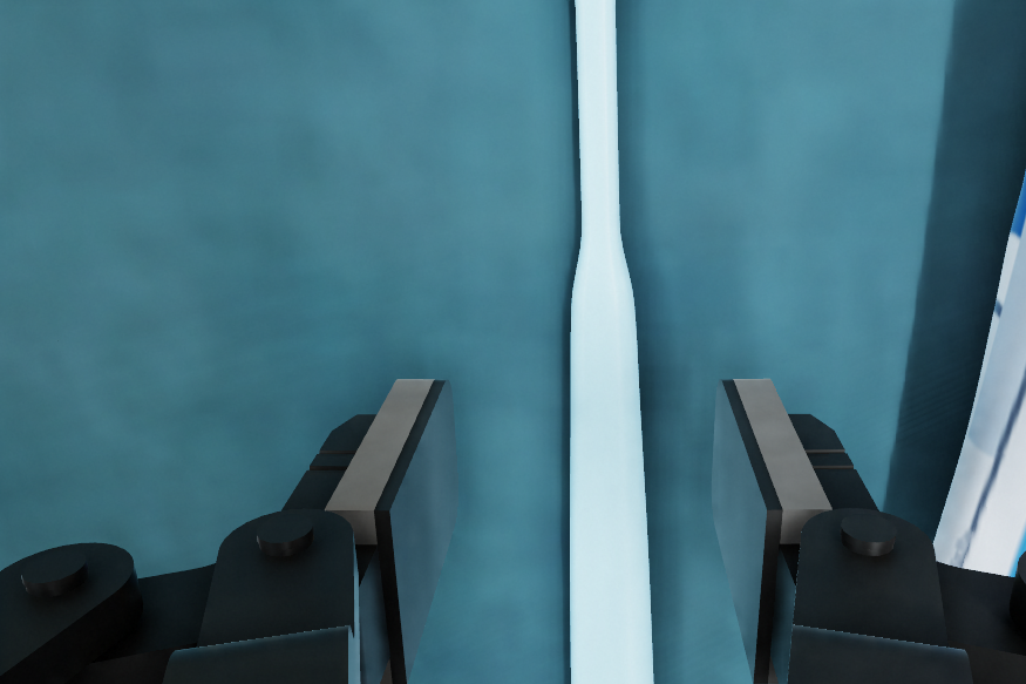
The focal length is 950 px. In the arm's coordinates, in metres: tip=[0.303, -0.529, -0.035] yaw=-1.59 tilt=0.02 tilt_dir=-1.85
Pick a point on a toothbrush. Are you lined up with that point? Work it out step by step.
Toothbrush: pixel (620, 590)
Spot straight below the gripper: (583, 394)
Gap right in the image: about 0.007 m
Gap up in the image: about -0.037 m
Image right, in the arm's axes = (cos(yaw), sin(yaw)) = (cos(-1.59), sin(-1.59)) = (-0.019, -1.000)
Image up, in the arm's axes = (-sin(yaw), cos(yaw)) = (1.000, -0.019)
Move = gap right * image right + gap up * image up = 0.007 * (-0.019, -1.000) + (-0.037) * (1.000, -0.019) = (-0.037, -0.006) m
Target = tip + move = (0.303, -0.529) + (-0.037, -0.006) = (0.266, -0.535) m
Length of the move = sqrt((-0.037)^2 + (-0.006)^2) = 0.037 m
Lined up (within 0.02 m)? 0.037 >= 0.02, so no
